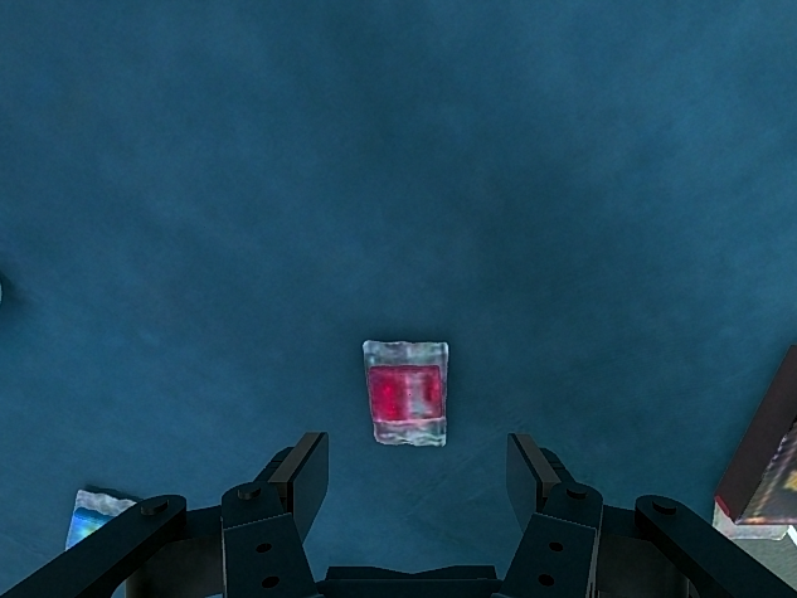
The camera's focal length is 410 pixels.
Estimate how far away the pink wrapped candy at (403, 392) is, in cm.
21.8
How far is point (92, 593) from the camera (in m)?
0.070
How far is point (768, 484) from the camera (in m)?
0.230
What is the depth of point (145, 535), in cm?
8.2
